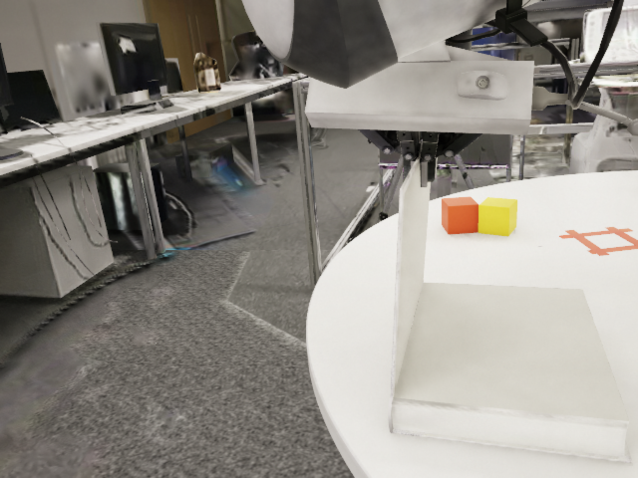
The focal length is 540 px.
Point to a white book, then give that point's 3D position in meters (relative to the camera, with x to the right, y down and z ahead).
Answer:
[546,383], at (0.191, 0.122, 0.457)

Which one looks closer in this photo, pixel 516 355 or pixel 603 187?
pixel 516 355

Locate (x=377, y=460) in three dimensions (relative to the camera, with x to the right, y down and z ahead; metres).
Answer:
(0.047, 0.179, 0.439)

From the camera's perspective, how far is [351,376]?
21.67 inches

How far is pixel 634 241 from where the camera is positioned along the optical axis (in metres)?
0.82

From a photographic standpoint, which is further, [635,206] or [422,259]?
[635,206]

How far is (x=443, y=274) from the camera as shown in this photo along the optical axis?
2.504ft

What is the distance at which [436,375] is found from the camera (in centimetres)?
48.1

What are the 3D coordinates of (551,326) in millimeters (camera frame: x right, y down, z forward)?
(232, 87, 542)

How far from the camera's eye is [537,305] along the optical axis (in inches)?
23.02

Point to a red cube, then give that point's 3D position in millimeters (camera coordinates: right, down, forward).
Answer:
(464, 221), at (239, -29, 898)

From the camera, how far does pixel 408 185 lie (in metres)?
0.42

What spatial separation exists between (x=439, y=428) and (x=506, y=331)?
0.14m

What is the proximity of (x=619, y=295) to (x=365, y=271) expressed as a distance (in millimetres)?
327

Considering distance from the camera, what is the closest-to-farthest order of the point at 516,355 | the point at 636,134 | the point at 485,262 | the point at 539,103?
the point at 636,134
the point at 539,103
the point at 516,355
the point at 485,262

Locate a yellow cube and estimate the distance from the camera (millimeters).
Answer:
[492, 223], 882 millimeters

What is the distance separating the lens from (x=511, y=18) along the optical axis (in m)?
0.21

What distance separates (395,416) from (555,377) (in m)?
0.14

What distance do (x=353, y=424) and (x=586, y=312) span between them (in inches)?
10.78

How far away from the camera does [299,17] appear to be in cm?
20.1
